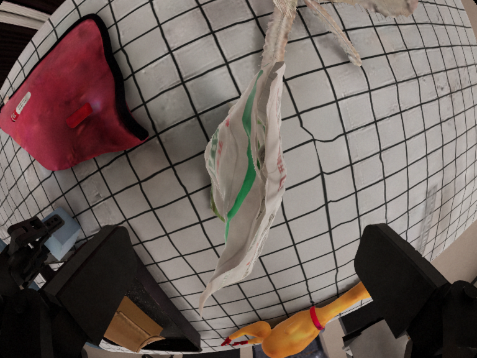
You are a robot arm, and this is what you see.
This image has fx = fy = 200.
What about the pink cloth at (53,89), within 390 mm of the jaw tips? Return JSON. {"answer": true}
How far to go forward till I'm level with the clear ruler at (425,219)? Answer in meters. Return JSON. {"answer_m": 0.146}
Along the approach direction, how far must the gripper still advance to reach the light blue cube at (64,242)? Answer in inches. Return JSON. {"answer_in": 4.0}
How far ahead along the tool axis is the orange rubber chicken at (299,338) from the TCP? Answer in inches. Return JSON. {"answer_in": 3.9}
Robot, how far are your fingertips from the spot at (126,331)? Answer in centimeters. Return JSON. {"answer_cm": 36.5}
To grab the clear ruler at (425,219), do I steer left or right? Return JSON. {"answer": "right"}
